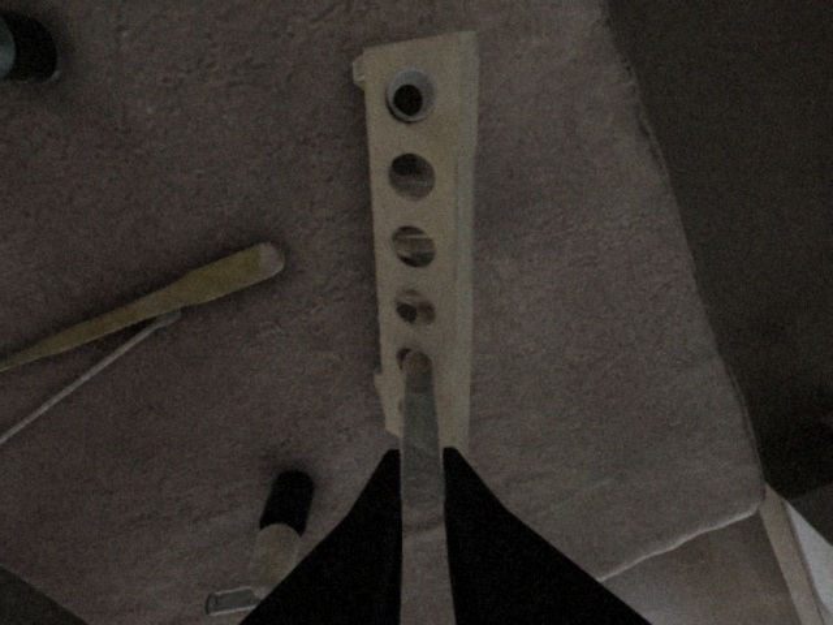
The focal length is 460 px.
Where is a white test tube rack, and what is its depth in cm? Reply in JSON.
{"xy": [435, 198], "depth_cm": 13.1}
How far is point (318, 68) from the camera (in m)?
0.166
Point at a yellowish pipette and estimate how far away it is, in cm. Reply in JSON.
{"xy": [231, 277], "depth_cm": 18.0}
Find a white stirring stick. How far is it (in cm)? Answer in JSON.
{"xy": [169, 315], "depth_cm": 19.8}
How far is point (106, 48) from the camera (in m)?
0.161
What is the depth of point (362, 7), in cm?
15.9
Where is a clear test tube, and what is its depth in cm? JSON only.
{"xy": [418, 444], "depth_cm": 11.4}
